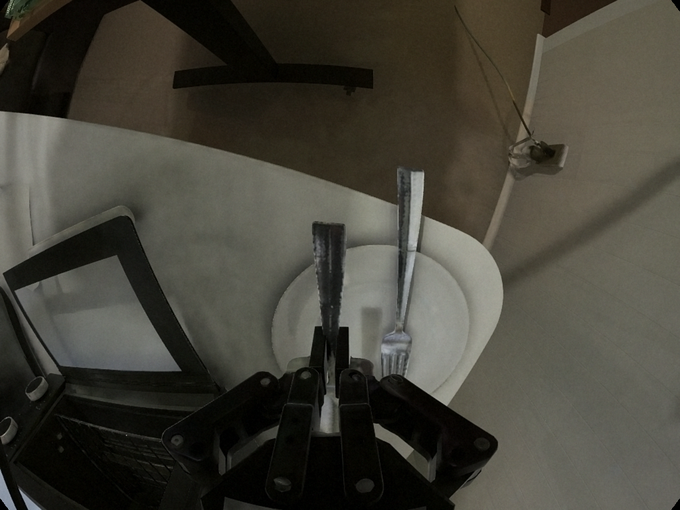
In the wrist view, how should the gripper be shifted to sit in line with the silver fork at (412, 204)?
Lining the jaws up with the silver fork requires a translation of 5.6 centimetres right and 7.1 centimetres up.
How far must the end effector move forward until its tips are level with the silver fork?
Only counting the approach direction, the silver fork is forward of the fingertip plane by 5.8 centimetres.
